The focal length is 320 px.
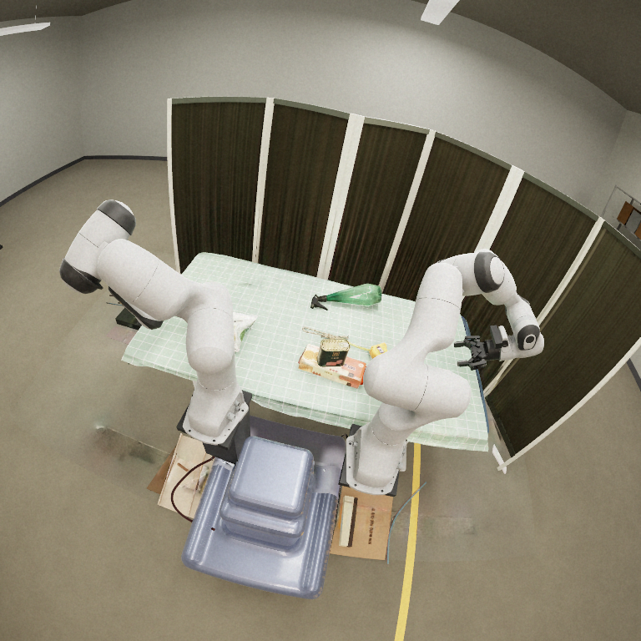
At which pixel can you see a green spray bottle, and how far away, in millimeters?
[362,293], 1345 millimeters

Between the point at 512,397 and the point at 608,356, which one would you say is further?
the point at 512,397

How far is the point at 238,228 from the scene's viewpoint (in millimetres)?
1783

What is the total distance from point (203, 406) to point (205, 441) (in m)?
0.106

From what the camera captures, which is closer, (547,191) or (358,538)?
(547,191)

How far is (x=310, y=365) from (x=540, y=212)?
1.264m

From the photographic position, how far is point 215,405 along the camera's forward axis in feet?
2.681

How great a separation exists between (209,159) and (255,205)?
0.395 meters

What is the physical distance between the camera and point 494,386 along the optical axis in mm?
1771

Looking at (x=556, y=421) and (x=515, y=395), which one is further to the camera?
(x=515, y=395)

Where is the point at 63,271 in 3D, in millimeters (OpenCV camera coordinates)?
(-528, -100, 497)

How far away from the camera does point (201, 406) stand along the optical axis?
81.3 centimetres

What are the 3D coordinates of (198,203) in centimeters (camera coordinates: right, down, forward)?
(-67.1, -64.4, 157.0)

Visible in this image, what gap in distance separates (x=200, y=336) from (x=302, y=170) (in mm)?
1153

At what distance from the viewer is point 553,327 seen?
1337 mm

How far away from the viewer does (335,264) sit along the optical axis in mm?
1674

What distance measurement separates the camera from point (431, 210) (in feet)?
5.267

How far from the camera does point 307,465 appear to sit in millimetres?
822

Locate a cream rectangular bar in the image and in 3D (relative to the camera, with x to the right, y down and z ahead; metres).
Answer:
[349,522], at (0.140, 0.981, 1.325)
